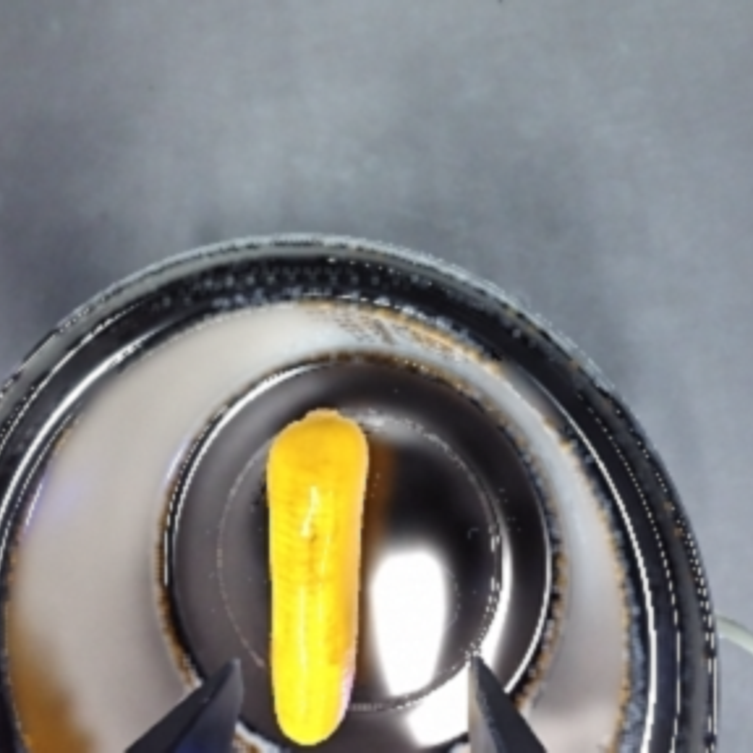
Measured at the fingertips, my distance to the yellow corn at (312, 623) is 66 millimetres.
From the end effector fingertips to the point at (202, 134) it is 313 millimetres.
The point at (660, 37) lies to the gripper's right.
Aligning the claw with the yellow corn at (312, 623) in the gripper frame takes 24 millimetres left and 29 millimetres down.
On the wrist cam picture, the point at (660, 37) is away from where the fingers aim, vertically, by 231 millimetres up.
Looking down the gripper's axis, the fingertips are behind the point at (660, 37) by 196 millimetres.
